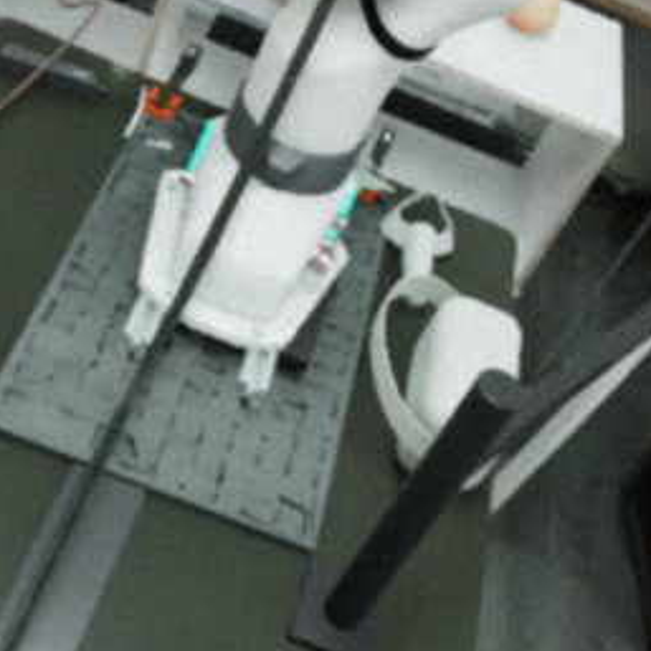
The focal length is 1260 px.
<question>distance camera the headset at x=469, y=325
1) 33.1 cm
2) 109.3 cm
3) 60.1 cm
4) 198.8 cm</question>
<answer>2</answer>
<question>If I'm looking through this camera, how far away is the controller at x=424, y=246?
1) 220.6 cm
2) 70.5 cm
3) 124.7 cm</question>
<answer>3</answer>
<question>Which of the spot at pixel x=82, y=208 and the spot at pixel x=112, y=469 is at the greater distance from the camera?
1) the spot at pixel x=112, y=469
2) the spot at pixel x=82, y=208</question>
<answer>2</answer>
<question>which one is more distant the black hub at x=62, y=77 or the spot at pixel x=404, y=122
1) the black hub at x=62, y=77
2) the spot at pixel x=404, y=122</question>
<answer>2</answer>
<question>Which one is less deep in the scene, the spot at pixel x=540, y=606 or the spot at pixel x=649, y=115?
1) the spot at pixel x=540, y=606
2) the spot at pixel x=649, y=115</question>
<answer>1</answer>
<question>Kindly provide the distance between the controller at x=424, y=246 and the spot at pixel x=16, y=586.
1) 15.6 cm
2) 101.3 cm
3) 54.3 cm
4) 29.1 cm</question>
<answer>3</answer>
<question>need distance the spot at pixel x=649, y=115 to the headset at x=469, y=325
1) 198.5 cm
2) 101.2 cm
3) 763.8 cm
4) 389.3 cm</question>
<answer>1</answer>
